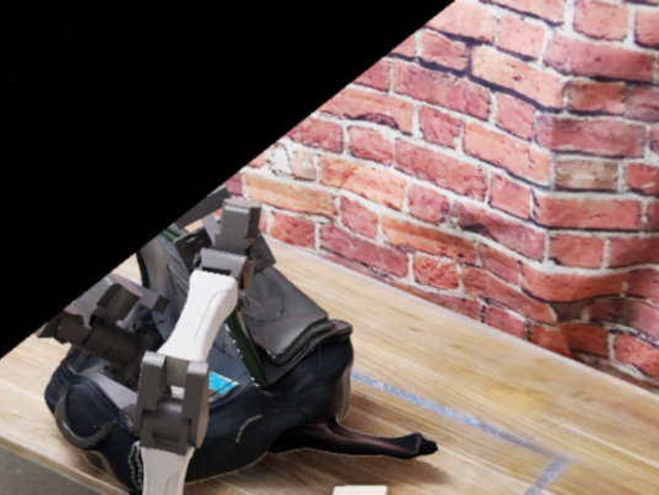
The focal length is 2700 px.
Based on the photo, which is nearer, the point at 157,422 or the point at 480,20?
the point at 157,422

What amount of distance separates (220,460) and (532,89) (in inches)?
30.62

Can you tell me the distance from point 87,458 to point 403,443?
0.495m

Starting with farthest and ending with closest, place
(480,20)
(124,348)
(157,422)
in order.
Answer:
(480,20)
(124,348)
(157,422)

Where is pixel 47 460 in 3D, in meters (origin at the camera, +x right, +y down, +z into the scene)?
(-0.440, 0.333, 4.219)

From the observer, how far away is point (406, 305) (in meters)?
4.629

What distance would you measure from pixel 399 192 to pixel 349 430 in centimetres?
50.4

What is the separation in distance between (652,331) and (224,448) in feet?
2.590

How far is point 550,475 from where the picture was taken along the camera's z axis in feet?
13.997

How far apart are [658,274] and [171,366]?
1.069 m

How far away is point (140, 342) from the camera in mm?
4105

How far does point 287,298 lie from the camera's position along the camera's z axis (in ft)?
14.073

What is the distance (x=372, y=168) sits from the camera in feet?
15.096

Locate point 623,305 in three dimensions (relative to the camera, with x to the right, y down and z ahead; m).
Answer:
(0.489, 0.095, 4.485)

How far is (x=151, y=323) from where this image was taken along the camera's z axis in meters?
4.452

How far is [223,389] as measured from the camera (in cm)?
426.2

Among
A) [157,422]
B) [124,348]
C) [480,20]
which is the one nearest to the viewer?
[157,422]

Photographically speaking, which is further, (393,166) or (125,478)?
(393,166)

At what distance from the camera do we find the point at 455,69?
441.3 centimetres

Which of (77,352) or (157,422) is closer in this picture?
(157,422)

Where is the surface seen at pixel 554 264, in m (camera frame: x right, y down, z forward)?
(0.368, 0.027, 4.419)

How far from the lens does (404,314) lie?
4.604 metres

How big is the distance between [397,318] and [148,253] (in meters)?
0.512
